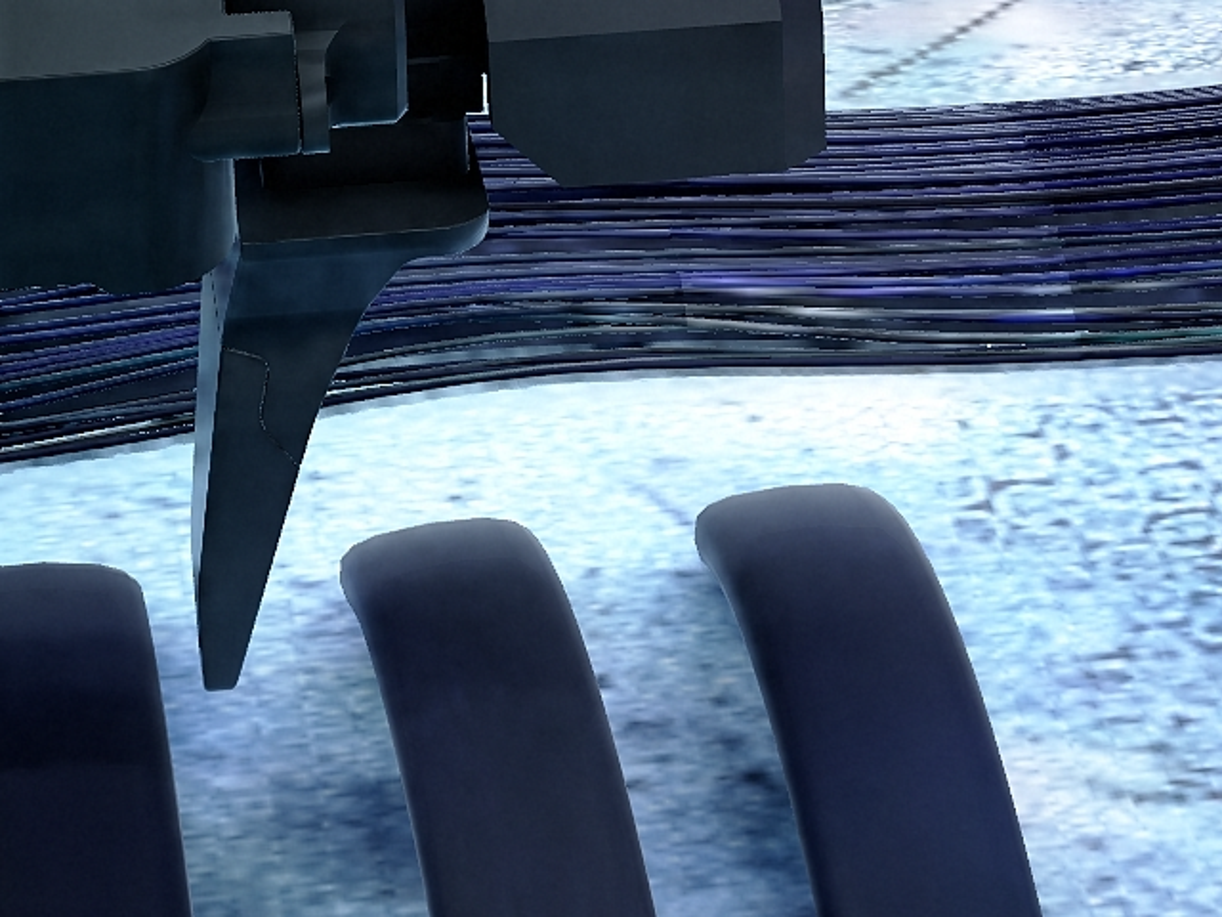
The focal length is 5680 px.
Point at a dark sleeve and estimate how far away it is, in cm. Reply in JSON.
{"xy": [877, 793], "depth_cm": 65.4}
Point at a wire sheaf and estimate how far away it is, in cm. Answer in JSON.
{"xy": [611, 272], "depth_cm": 78.9}
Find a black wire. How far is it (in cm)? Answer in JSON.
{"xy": [946, 199], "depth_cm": 79.7}
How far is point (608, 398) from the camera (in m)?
0.78
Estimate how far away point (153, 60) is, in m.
0.57
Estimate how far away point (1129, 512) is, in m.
0.75
